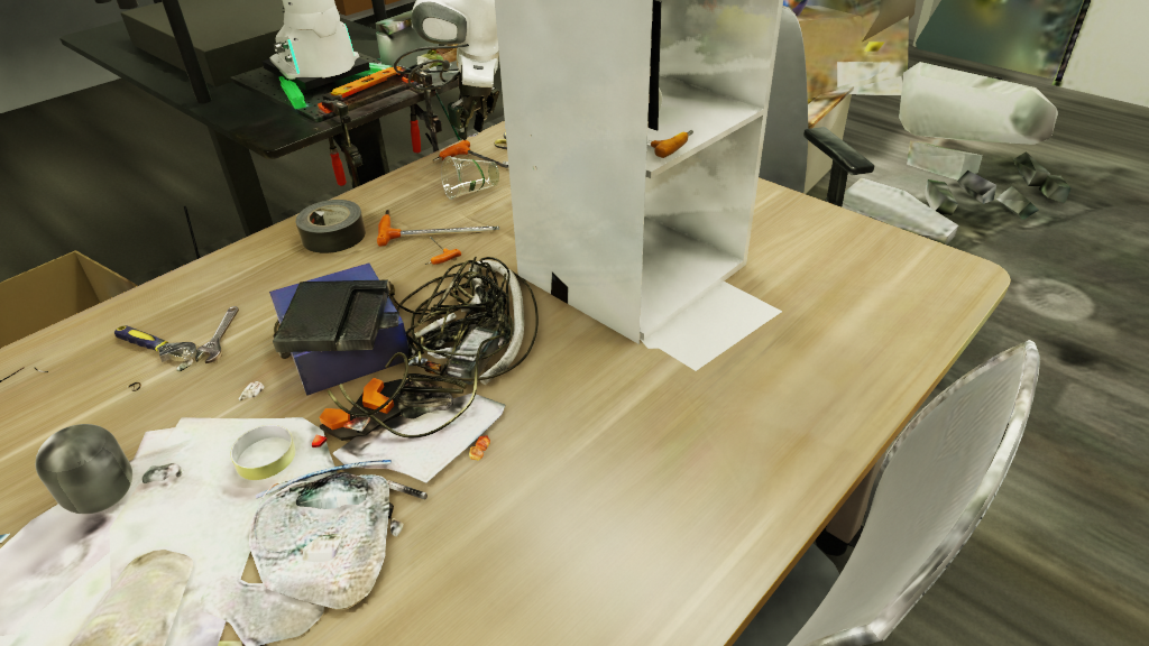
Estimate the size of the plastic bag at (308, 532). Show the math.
Physical span ≈ 17.8 cm
Edge pixels: (250, 529), (385, 536)
Span in the image = √((385 - 250)² + (536 - 529)²) = 135 px
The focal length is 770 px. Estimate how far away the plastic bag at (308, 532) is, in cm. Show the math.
Distance = focal length · physical span / span in the image = 770 · 17.8 / 135 = 101.5 cm
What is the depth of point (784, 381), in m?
1.19
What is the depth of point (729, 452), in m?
1.08
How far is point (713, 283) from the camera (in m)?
1.37
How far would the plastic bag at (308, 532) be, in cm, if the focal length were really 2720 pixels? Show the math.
Distance = focal length · physical span / span in the image = 2720 · 17.8 / 135 = 358.6 cm
